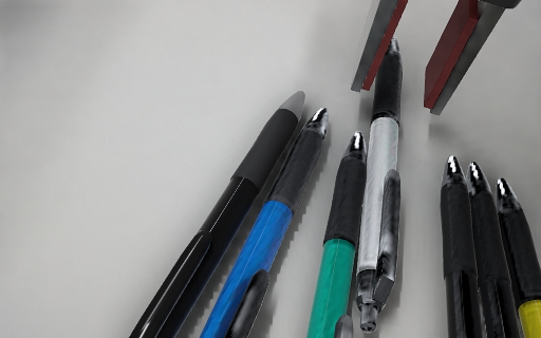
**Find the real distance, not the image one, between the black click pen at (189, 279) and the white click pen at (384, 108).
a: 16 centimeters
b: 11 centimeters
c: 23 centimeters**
b

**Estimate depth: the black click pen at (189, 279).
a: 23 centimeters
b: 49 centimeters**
a

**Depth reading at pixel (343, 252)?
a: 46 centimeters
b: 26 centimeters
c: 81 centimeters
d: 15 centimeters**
b

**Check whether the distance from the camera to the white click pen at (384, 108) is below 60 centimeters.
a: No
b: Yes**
b

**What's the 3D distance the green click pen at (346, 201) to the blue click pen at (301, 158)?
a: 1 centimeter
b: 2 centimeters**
b

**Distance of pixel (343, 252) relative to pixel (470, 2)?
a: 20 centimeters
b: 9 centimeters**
b

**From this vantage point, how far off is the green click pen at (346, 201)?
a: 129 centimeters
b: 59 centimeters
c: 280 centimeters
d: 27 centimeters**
d

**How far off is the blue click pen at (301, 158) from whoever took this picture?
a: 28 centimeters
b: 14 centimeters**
a

